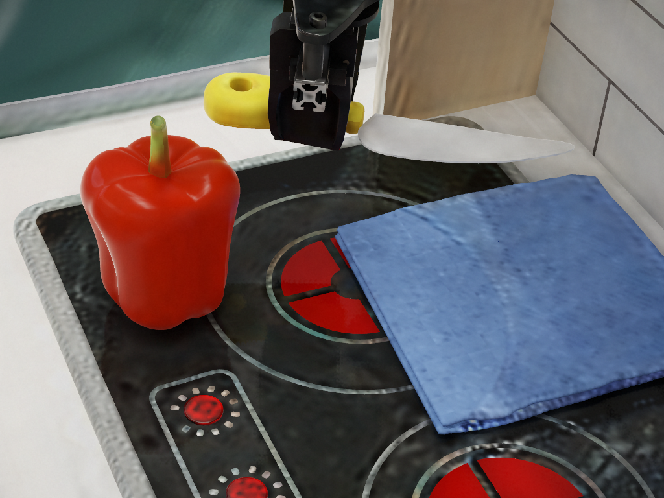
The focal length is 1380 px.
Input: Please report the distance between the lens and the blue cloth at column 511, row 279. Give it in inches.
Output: 19.1 inches
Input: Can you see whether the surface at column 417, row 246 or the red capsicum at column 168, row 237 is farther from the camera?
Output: the surface at column 417, row 246
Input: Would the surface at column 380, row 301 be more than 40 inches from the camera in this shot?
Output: no
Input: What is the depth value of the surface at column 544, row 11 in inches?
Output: 22.2 inches
